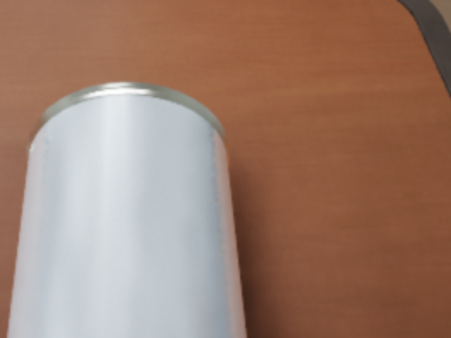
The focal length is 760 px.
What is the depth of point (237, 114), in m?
0.251
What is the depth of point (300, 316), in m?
0.202
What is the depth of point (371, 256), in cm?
21.4
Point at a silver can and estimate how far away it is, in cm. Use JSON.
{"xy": [151, 285], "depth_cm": 14.5}
